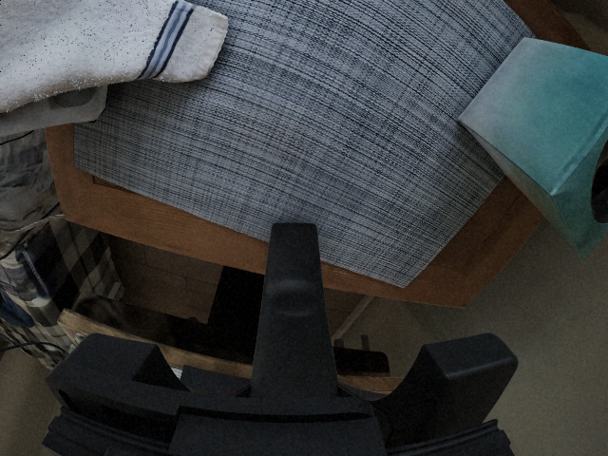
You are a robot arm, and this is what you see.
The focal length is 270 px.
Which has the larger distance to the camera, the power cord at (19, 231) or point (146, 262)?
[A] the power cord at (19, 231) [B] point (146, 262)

B

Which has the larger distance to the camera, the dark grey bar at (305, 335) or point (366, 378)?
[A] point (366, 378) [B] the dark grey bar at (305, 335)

A

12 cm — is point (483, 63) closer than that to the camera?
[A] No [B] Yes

A

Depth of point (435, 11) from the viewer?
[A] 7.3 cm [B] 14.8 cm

B

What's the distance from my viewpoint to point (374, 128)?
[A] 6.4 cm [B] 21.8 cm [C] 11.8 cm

B

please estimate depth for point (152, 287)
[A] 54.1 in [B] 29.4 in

A

